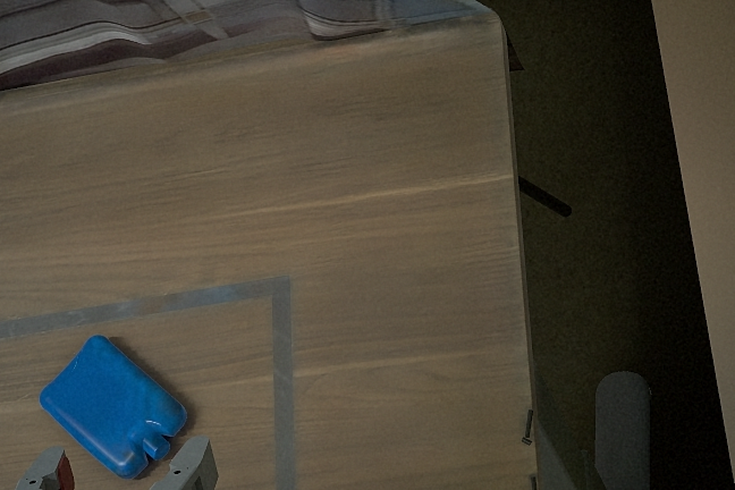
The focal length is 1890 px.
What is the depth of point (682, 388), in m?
2.532
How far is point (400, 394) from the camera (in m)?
1.697
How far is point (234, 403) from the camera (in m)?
1.743
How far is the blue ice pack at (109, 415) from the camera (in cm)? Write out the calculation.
Physical size ~ 8.8 cm
Edges: (82, 446), (146, 374)
Apparent size = sqrt((146 - 82)**2 + (446 - 374)**2) = 96 px
Distance = focal length * physical size / apparent size = 1890 * 8.8 / 96 = 173.2 cm
